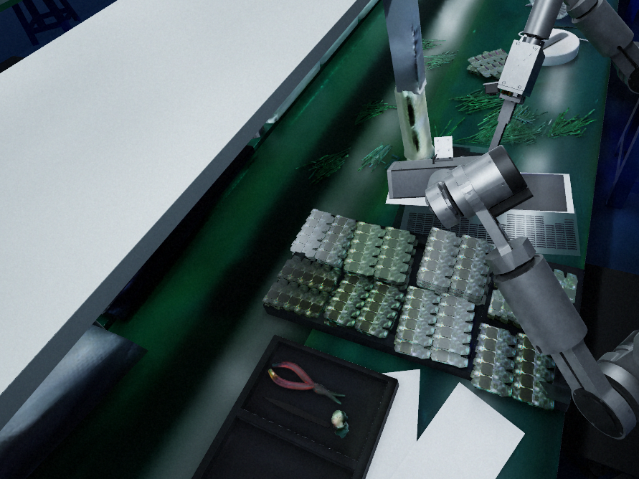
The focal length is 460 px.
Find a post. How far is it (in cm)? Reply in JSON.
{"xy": [403, 36], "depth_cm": 84.6}
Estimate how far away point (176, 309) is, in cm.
88.6
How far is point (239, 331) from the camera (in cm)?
82.8
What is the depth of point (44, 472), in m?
0.71
